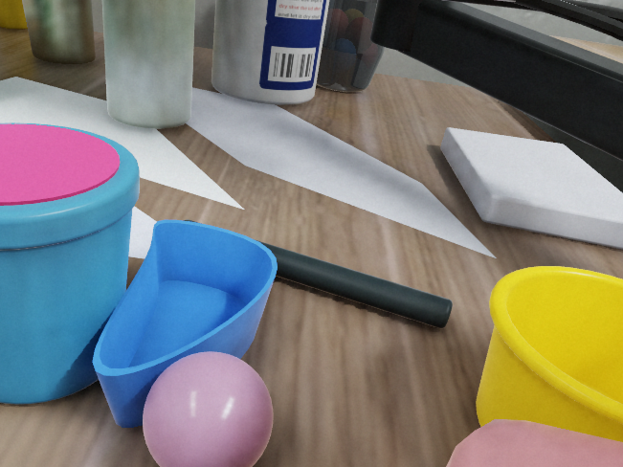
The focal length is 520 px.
Operator: What's the depth of the pale translucent cylinder seen at column 141, row 70 in this frame? Reply in plain English.
Robot: Around 38.3cm.
Operator: How much distance separates the camera from the pink ball seen at column 190, row 423? Reply in plain English.
Robot: Around 13.1cm.
Operator: Tell me the distance between the pink ball seen at column 190, row 423 and the spot at pixel column 48, row 238. Reply in plain English.
Robot: Just about 6.1cm.
